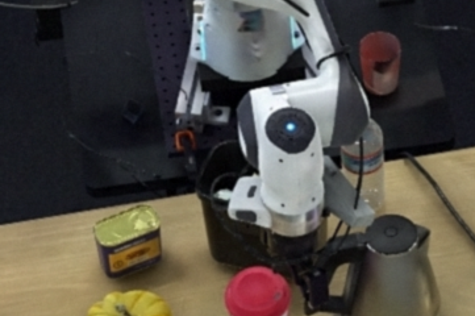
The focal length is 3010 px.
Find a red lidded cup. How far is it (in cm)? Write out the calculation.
Location: (251, 290)
Edges: (225, 295), (290, 295)
Size in the image = 290 − 225 = 65 px
Physical size ≈ 9.5 cm
Distance from the camera = focal length × physical size ÷ size in the image = 3010 × 9.5 ÷ 65 = 439.9 cm
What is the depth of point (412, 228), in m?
4.422
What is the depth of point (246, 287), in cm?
436.8
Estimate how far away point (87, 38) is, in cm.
500.1
